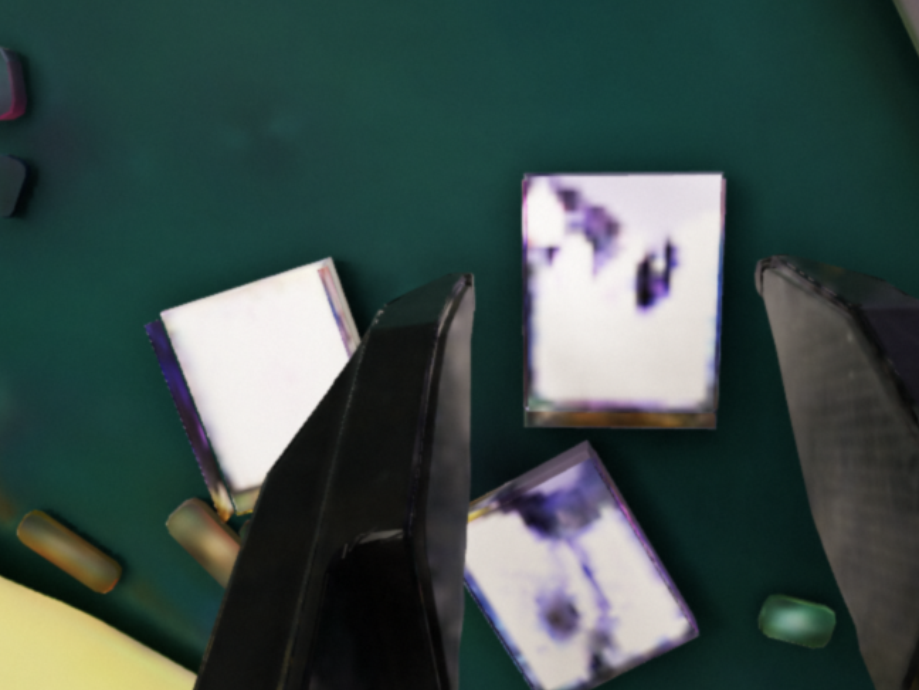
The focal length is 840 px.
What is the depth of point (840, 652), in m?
0.129
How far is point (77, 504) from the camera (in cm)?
13.3
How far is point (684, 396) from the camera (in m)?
0.118
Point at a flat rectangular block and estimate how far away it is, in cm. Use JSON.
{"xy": [524, 555], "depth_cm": 12.4}
